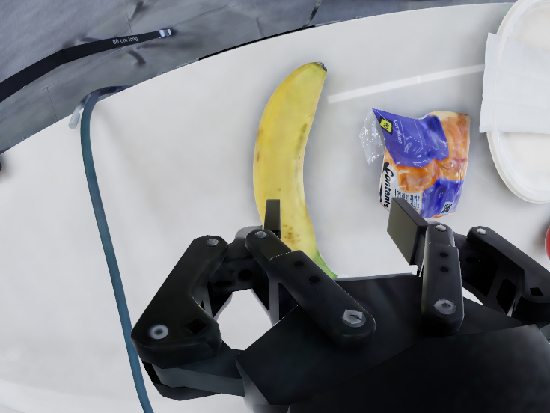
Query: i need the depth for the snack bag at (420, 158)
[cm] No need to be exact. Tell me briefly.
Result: Estimated at 22 cm.
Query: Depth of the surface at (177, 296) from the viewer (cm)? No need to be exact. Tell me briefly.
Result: Approximately 9 cm.
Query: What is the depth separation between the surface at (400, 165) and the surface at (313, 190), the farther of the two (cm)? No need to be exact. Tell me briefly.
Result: Something like 5 cm.
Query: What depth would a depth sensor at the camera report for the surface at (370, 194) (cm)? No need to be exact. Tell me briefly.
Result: About 27 cm from the camera.
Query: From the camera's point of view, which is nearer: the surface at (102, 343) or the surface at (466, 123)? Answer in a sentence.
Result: The surface at (466, 123) sits closer.
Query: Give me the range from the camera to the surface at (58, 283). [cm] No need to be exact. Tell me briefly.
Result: 33 cm or so.
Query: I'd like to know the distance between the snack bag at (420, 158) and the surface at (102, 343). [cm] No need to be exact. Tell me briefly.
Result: roughly 45 cm
